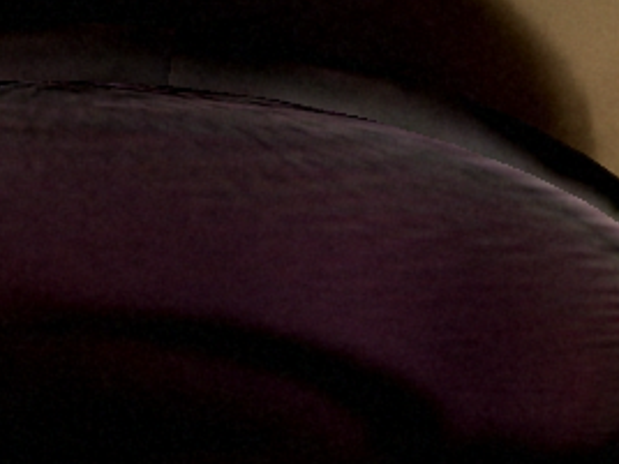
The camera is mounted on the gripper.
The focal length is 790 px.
The estimated depth of the pink insole at [500, 317] from the camera is 0.053 m.
The distance between the lens and the surface at [537, 317] is 0.053 m.
From the camera's viewpoint, the closer of the surface at [179, 446] and the surface at [213, 128] is the surface at [213, 128].
